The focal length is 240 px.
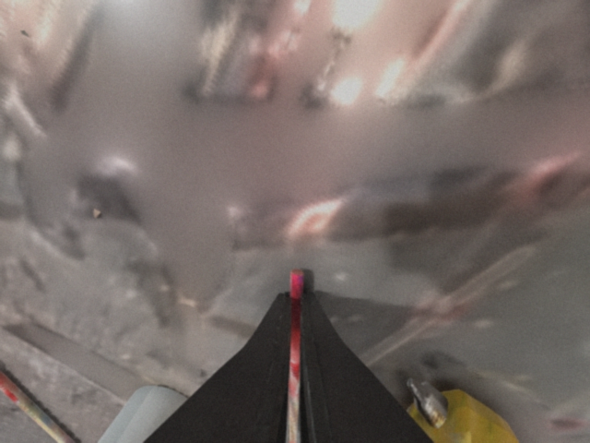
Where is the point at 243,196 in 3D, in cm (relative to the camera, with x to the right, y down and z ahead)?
(-1.8, -0.9, 8.2)

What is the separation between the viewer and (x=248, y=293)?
0.327 feet

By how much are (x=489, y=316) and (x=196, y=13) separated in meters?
0.143

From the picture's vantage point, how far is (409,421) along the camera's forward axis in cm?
3.8

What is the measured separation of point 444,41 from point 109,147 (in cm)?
10.3

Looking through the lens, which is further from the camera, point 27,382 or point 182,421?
point 27,382

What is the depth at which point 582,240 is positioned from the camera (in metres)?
0.081

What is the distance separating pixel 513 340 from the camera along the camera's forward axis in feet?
0.331

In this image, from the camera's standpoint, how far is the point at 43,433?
6.24 inches

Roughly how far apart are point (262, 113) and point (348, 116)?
0.084 feet

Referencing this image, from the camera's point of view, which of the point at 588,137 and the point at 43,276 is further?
the point at 43,276

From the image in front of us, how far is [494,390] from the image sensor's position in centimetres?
11.4

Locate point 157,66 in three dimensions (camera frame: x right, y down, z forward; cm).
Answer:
(-3.9, -4.4, 6.8)

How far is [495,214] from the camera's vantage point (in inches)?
3.12

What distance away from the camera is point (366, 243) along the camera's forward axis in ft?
0.284

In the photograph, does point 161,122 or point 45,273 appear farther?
point 45,273

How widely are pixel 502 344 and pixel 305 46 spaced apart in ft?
0.449
